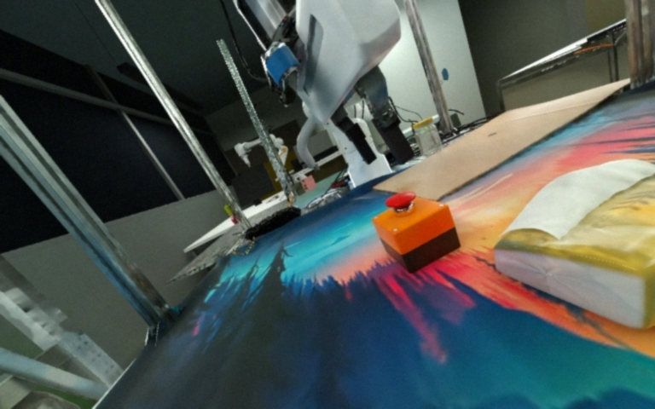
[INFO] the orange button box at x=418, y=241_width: 9.7 cm
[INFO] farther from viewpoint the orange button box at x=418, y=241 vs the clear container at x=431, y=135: The clear container
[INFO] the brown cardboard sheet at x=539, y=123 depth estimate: 46.5 cm
